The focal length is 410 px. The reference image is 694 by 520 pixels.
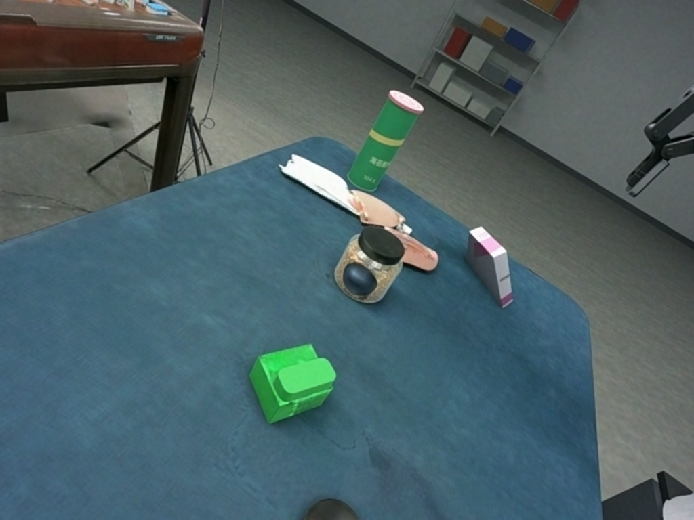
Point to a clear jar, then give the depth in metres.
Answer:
(372, 285), 0.554 metres

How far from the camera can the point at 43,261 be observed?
0.421 m

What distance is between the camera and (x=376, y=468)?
40.8 centimetres

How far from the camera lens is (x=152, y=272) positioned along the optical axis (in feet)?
1.535

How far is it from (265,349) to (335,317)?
11.3 cm

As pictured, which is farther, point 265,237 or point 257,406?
point 265,237

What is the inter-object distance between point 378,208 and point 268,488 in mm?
530

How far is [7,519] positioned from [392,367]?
0.374 metres

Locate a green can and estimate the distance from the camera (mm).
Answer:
[374,154], 791 mm

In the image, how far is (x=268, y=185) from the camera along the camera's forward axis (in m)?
0.702

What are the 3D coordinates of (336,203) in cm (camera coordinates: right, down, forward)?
(-1.9, -10.4, 75.2)

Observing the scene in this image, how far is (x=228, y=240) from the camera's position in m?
0.561

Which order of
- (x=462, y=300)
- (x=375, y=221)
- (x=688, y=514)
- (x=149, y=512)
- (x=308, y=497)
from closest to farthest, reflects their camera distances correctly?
(x=149, y=512)
(x=308, y=497)
(x=688, y=514)
(x=462, y=300)
(x=375, y=221)

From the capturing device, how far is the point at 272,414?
38.6cm

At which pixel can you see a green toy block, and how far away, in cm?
(293, 388), 37.4 cm

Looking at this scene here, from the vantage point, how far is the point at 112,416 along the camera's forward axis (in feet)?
1.126

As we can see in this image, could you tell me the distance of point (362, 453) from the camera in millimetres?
413

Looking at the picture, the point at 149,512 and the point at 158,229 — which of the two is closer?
the point at 149,512

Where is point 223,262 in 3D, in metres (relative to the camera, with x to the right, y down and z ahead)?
(-0.159, 0.003, 0.526)

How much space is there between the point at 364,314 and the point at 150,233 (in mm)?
297
